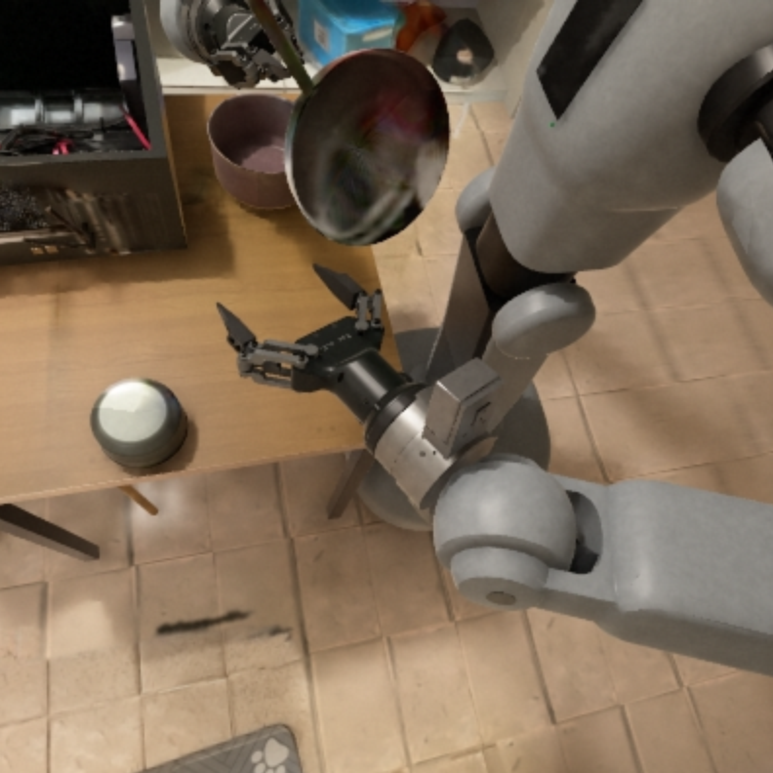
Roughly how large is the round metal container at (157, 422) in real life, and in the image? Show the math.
Physical size ≈ 12.3 cm
Edges: (119, 382), (159, 464)
Size in pixels = sqrt((159 - 119)^2 + (464 - 382)^2) = 91 px
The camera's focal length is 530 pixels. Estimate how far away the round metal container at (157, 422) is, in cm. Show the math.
Depth = focal length * physical size / size in pixels = 530 * 12.3 / 91 = 71.6 cm
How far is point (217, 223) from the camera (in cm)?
90.8
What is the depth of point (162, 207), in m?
0.785
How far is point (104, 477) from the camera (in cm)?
72.5
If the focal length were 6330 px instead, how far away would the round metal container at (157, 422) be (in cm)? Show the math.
Depth = focal length * physical size / size in pixels = 6330 * 12.3 / 91 = 855.6 cm
